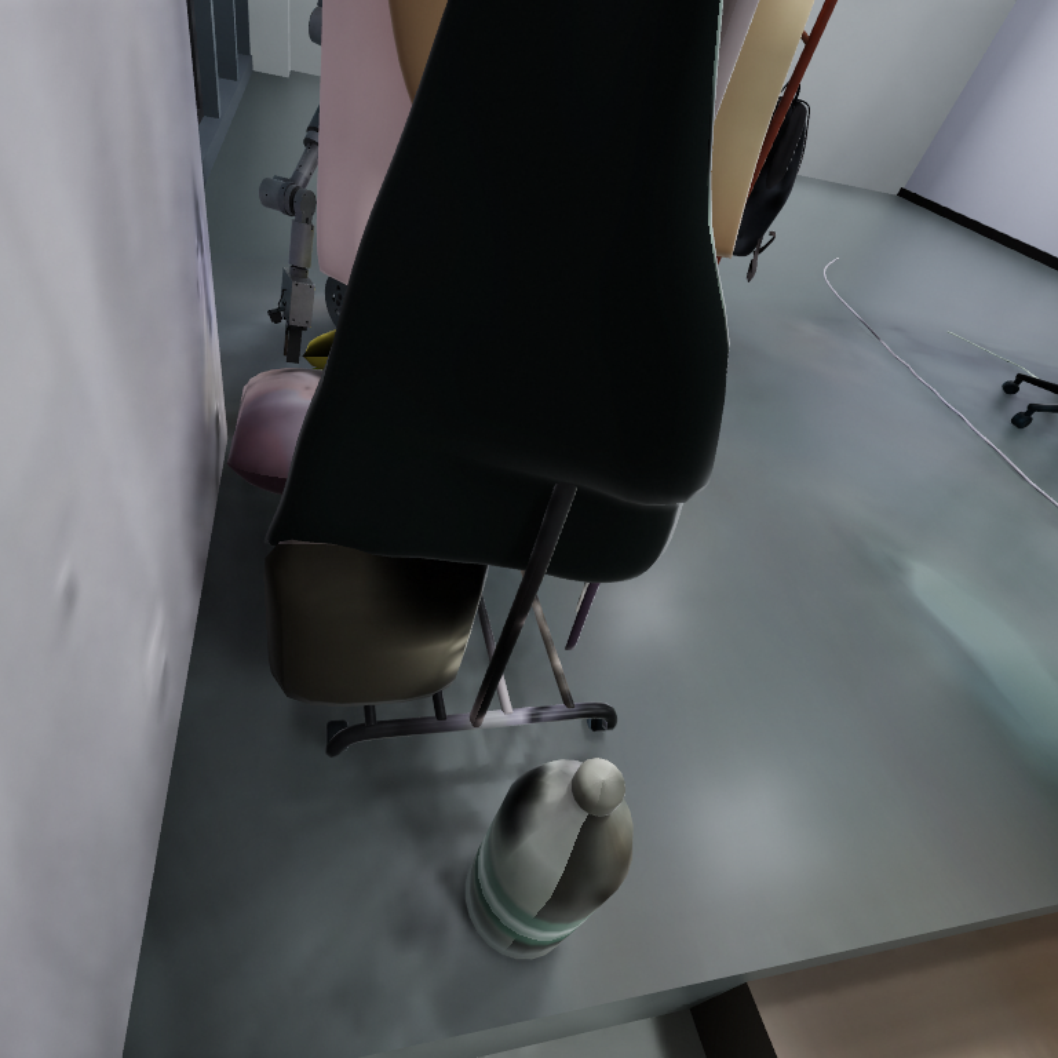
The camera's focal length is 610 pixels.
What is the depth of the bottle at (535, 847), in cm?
64.0
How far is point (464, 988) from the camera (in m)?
0.74
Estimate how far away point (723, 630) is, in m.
1.27
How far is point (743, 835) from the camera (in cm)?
95.0
